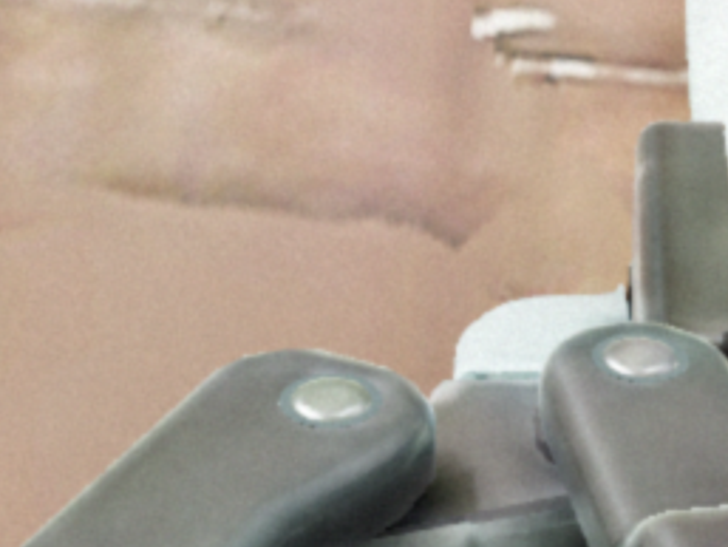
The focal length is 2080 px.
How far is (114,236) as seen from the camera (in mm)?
222

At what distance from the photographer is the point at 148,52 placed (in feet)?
0.730

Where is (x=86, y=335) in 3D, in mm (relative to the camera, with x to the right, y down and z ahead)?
(-29, 7, 222)

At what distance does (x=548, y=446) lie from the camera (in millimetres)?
125

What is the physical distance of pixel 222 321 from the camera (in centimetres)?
22.1

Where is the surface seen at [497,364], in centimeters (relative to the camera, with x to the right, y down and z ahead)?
(0.9, 0.6, 13.5)

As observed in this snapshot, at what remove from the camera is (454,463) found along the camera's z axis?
12.6cm

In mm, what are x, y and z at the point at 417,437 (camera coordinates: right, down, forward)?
(3, 9, 119)

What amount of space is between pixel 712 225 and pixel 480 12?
3.08 inches

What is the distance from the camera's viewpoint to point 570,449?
4.64 inches

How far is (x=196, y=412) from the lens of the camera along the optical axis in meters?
0.120

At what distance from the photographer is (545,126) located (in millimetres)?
218

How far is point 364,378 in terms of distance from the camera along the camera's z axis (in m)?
0.123

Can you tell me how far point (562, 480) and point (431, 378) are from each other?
98mm
